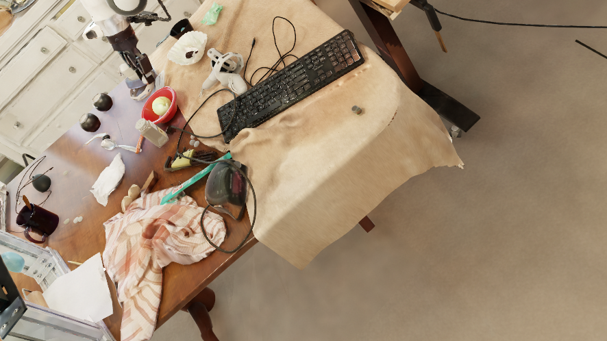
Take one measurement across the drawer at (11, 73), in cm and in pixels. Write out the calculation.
Actual size ≈ 14.3 cm
Edge pixels: (4, 66), (24, 86)
Size in pixels = sqrt((24 - 4)^2 + (86 - 66)^2) = 28 px
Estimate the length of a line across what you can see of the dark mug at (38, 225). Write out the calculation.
Actual size ≈ 12.1 cm
Edge pixels: (17, 215), (52, 232)
Size in pixels = sqrt((52 - 17)^2 + (232 - 215)^2) = 39 px
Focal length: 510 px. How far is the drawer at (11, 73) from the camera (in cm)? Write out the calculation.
Depth = focal length * actual size / size in pixels = 510 * 14.3 / 28 = 260.5 cm
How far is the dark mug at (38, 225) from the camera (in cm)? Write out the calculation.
Depth = focal length * actual size / size in pixels = 510 * 12.1 / 39 = 158.2 cm
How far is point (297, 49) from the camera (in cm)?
150.3
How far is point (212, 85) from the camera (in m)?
1.600
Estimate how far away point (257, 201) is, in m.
1.272
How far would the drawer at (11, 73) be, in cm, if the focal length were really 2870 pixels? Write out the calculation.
Depth = focal length * actual size / size in pixels = 2870 * 14.3 / 28 = 1465.8 cm
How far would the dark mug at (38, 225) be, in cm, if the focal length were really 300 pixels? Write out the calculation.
Depth = focal length * actual size / size in pixels = 300 * 12.1 / 39 = 93.1 cm
